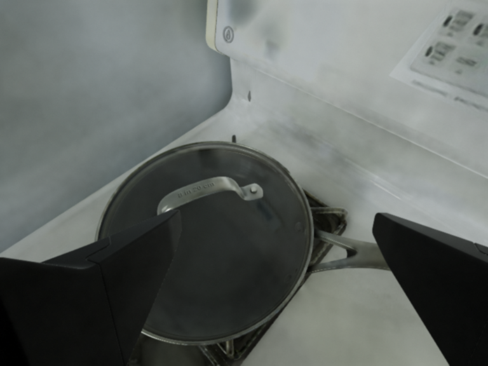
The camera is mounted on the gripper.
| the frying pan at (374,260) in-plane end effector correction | Right by 4 inches and down by 3 inches. |
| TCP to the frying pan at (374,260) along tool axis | 3 inches. |
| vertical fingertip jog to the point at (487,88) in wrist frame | Up by 2 inches. |
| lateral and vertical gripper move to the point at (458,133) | Right by 6 inches and up by 1 inch. |
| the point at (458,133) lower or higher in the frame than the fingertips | Higher. |
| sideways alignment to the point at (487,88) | Right by 7 inches. |
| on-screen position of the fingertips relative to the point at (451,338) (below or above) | Above. |
